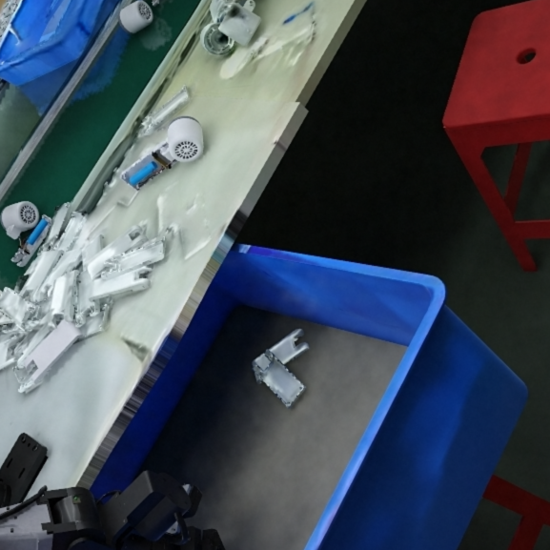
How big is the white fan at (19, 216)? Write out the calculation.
Physical size ≈ 7.0 cm
Edge pixels: (4, 228), (34, 206)
Apparent size = √((34 - 4)² + (228 - 206)²) = 37 px
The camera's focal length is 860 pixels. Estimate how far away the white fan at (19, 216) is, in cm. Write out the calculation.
Distance from the camera = focal length × physical size / apparent size = 860 × 7.0 / 37 = 162.7 cm
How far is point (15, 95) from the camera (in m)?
2.08
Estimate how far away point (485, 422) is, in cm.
105.1
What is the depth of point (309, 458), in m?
1.24
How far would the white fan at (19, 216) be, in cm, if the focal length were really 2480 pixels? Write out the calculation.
Distance from the camera = focal length × physical size / apparent size = 2480 × 7.0 / 37 = 469.2 cm
